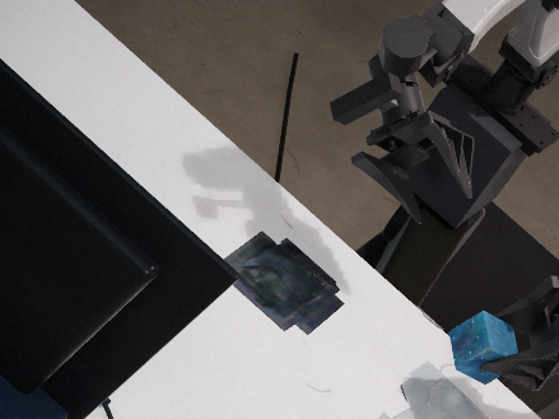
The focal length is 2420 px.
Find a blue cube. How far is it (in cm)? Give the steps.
Pixel: (498, 343)
Endpoints: (466, 374), (496, 318)
Span in pixels = √((496 − 466)² + (374 − 318)²) = 64 px
True span ≈ 8.0 cm
Distance = focal length × true span / span in pixels = 2420 × 8.0 / 64 = 302.5 cm
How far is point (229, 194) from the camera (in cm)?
313.3
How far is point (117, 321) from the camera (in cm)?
259.6
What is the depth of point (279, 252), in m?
3.102
